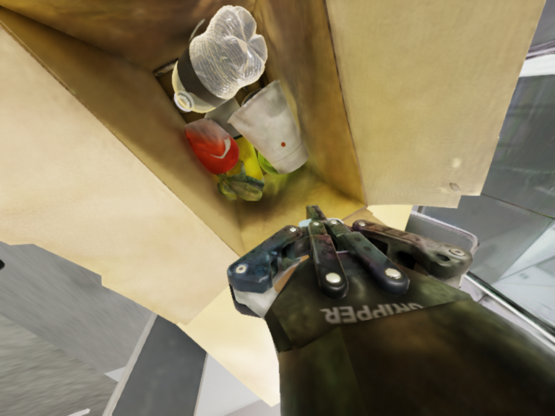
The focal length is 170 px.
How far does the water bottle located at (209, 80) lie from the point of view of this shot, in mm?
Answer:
The camera is 193 mm from the water bottle located at (209, 80).
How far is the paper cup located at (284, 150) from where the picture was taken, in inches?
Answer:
The paper cup located at (284, 150) sits about 9.7 in away.
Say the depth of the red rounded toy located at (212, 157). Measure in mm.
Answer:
The camera is 232 mm from the red rounded toy located at (212, 157).
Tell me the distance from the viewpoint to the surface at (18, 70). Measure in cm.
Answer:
I'd estimate 8.9 cm.
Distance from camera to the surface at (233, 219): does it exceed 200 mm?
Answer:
Yes.
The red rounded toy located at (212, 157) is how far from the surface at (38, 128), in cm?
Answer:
Straight line: 14.5 cm.
